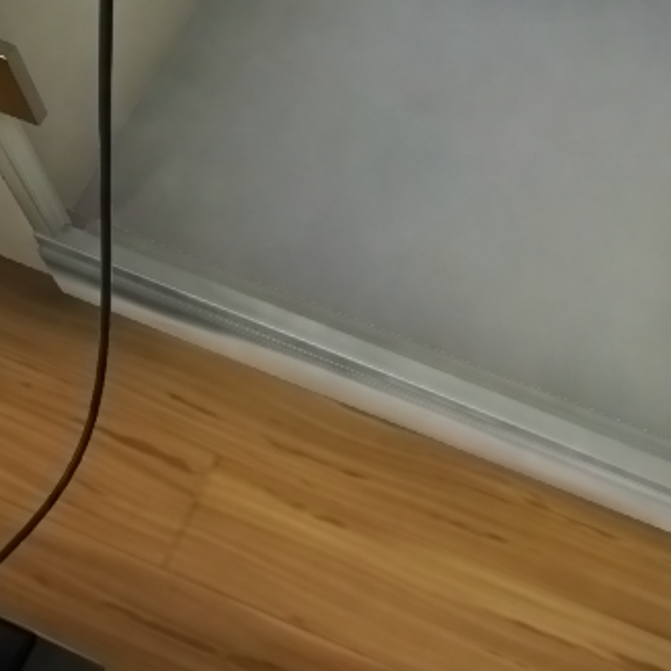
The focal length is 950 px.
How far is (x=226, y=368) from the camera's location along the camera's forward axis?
120.9 cm

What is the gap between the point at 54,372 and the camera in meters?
1.215

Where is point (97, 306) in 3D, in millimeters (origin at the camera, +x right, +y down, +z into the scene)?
(-305, -31, 1255)

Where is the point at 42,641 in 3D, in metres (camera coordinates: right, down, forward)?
(-0.096, 0.101, 0.305)

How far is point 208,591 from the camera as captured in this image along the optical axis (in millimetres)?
1080

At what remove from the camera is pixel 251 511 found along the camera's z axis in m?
1.122

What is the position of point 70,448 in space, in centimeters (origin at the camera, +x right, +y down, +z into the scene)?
(-32.2, 14.2, 116.7)

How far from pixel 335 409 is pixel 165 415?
0.210 m

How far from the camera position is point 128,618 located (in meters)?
1.069

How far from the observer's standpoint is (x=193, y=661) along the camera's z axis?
3.424 feet

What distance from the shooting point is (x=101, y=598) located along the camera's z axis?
1.081 m

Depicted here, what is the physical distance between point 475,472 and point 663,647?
0.965 feet

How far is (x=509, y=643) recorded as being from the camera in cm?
104.0

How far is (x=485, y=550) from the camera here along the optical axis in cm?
109.0
